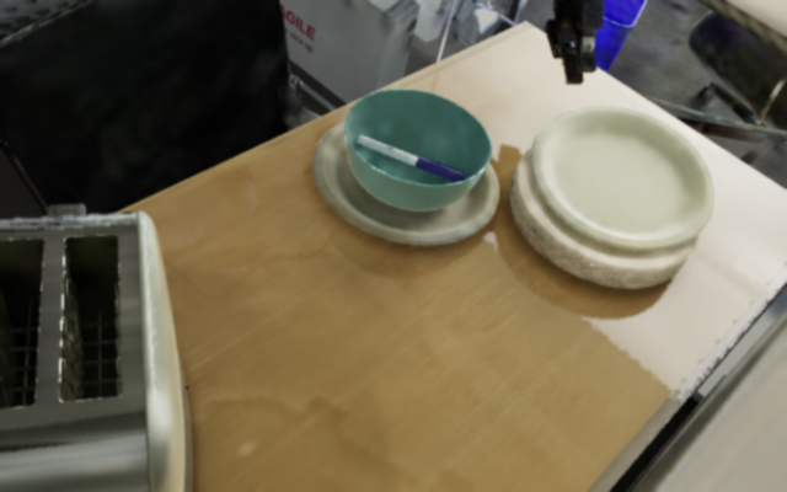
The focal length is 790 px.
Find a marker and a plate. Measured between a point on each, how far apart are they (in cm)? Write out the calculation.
Marker: at (379, 148), depth ≈ 92.5 cm
Plate: at (617, 160), depth ≈ 97.5 cm
Offset across the image ≈ 29.3 cm
Depth offset = 97.5 − 92.5 = 5.0 cm
Total distance = √(offset across the image² + depth offset²) = √(29.3² + 5.0²) = 29.7 cm
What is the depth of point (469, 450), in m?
0.721
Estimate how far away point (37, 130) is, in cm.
81.1
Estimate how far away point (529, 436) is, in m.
0.744
